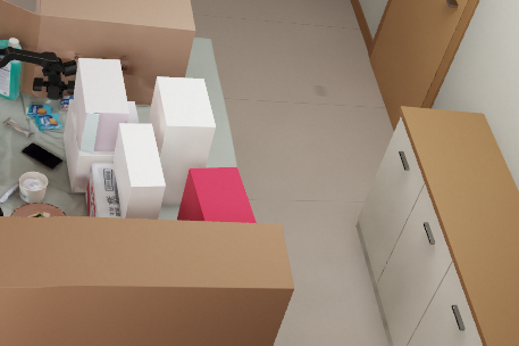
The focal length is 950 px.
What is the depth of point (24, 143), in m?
4.097
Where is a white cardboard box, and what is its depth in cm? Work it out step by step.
Pixel: (100, 98)
Endpoints: (95, 59), (107, 151)
Span in pixels = √((107 − 95)² + (151 − 59)²) = 93 px
True span ≈ 38.9 cm
Depth = focal length × true span ÷ span in pixels = 950 × 38.9 ÷ 93 = 397.4 cm
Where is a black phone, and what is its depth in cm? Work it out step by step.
Pixel: (45, 156)
Endpoints: (26, 146), (58, 166)
Span in pixels = √((58 − 26)² + (166 − 146)²) = 38 px
True span ≈ 16.6 cm
Depth = focal length × true span ÷ span in pixels = 950 × 16.6 ÷ 38 = 415.0 cm
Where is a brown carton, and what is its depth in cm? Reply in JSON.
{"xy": [174, 297], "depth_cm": 320.1}
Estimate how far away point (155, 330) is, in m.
3.307
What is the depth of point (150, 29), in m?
4.208
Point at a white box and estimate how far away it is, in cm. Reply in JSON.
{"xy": [132, 169], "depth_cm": 360.9}
